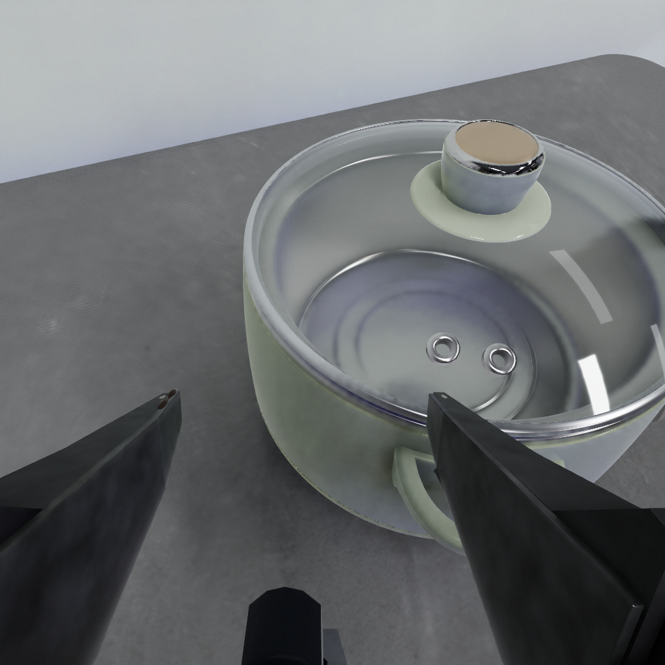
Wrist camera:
From the lens, point (288, 132) is about 60 cm away.
Of point (465, 582) and point (546, 431), the one nearer the lens is point (546, 431).
The camera sees point (612, 561) at a depth of 7 cm.
Looking through the camera, point (34, 323) is about 41 cm away.
Point (291, 502) sits deeper in the scene than point (72, 586), by 23 cm.
The estimated distance from point (612, 561) to point (288, 132) is 60 cm.
